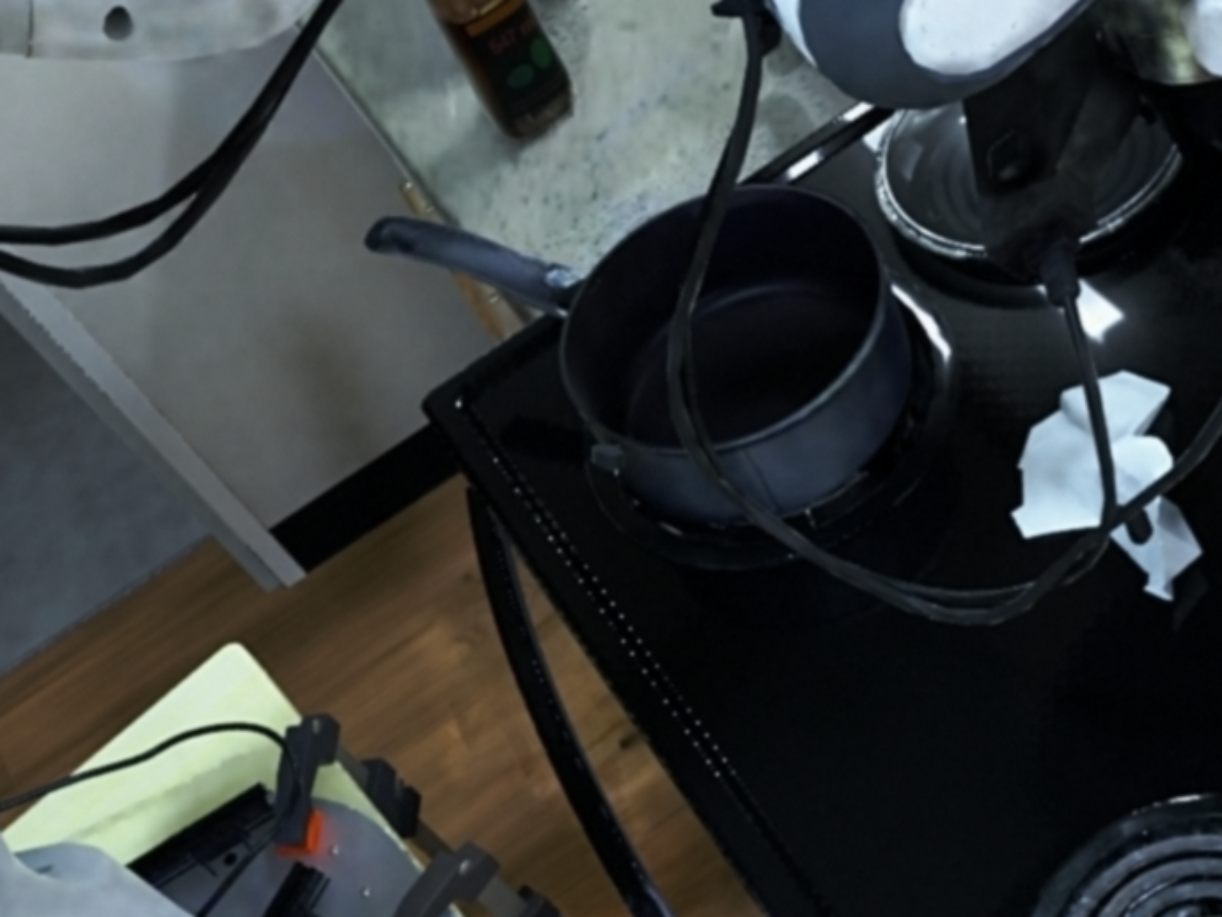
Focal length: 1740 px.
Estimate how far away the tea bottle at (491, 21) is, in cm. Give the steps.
True size ≈ 6.7 cm
Edge pixels: (449, 44), (530, 1)
Size in the image = √((530 − 449)² + (44 − 1)²) = 92 px
Distance = focal length × true size ÷ size in the image = 1740 × 6.7 ÷ 92 = 126.7 cm
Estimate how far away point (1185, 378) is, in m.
0.972
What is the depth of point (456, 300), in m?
2.210
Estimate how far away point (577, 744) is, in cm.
104.0
